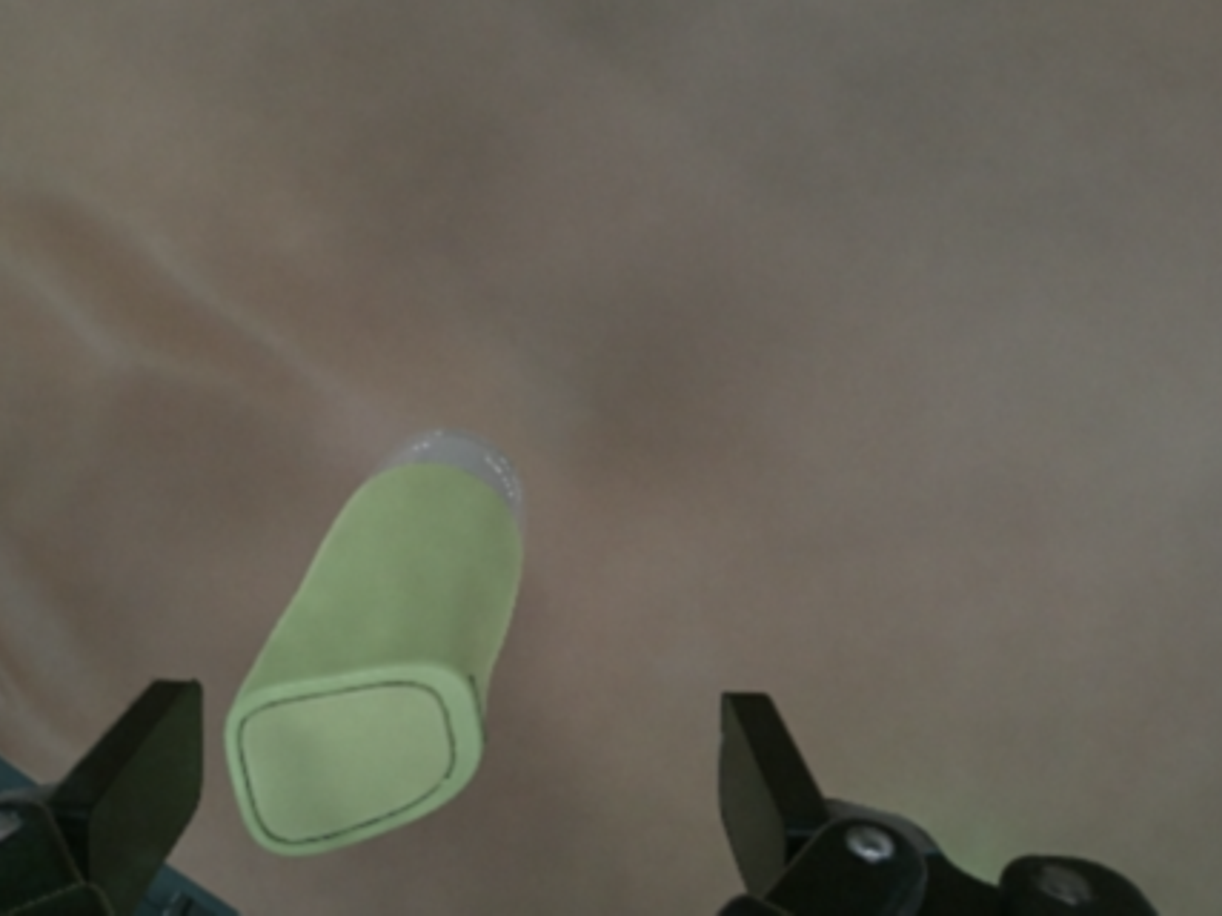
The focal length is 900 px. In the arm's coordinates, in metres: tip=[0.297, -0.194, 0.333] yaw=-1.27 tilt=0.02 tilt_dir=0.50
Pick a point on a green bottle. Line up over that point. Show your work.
Green bottle: at (479, 456)
Going straight down, the gripper lands at: (514, 441)
Error right in the image ≈ -0.014 m
Error up in the image ≈ 0.003 m
Image right, in the arm's axes = (cos(yaw), sin(yaw)) = (cos(-1.27), sin(-1.27)) = (0.296, -0.955)
Image up, in the arm's axes = (-sin(yaw), cos(yaw)) = (0.955, 0.296)
Move = error right * image right + error up * image up = -0.014 * (0.296, -0.955) + 0.003 * (0.955, 0.296) = (-0.001, 0.014) m
Target = tip + move = (0.297, -0.194) + (-0.001, 0.014) = (0.296, -0.180) m
Length of the move = sqrt((-0.001)^2 + 0.014^2) = 0.014 m
Lined up before the move (within 0.02 m)? 0.014 < 0.02, so yes
